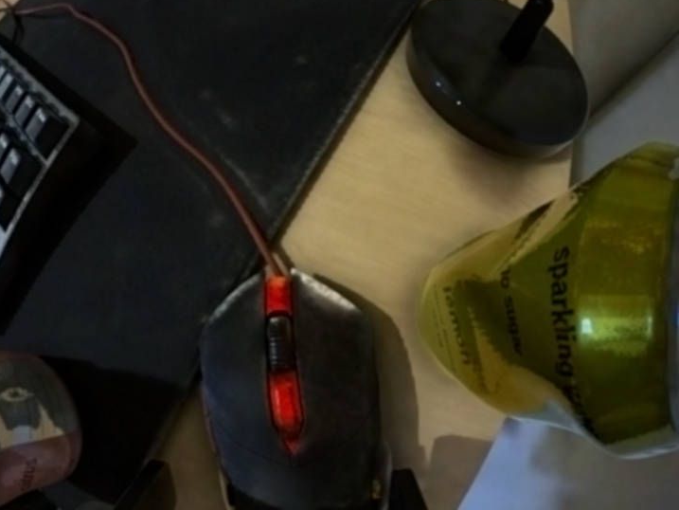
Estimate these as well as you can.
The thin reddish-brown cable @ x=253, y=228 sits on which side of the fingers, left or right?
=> left
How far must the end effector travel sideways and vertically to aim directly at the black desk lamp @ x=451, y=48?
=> right: 8.2 centimetres and up: 18.4 centimetres
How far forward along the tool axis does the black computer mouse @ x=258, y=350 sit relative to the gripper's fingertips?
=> 0.5 centimetres
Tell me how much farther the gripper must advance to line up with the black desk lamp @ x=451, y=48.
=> 4.2 centimetres
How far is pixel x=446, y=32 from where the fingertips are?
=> 21.8 centimetres
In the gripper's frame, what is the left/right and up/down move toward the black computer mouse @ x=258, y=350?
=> left: 0.6 centimetres and up: 5.0 centimetres
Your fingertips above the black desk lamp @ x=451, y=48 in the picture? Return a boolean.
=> false
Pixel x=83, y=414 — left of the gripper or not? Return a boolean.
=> true
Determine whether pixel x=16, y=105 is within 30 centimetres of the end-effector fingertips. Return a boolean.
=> true
